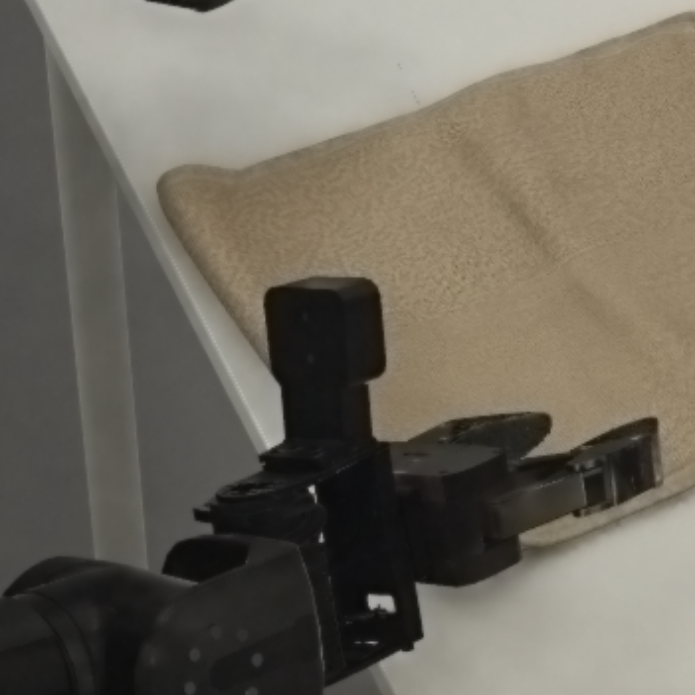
The range from the camera to the surface at (412, 410) is 206 centimetres.
Between the surface at (557, 84) and the surface at (234, 185), the distance is 21 centimetres.
The camera's distance to the surface at (408, 408) comes out to 206 centimetres.
The surface at (234, 185) appears at a camera distance of 220 centimetres.
The segment joining the surface at (408, 408) and the surface at (442, 525) has a length of 30 centimetres.
The additional distance from the camera to the surface at (557, 84), beyond the surface at (270, 589), is 62 centimetres.
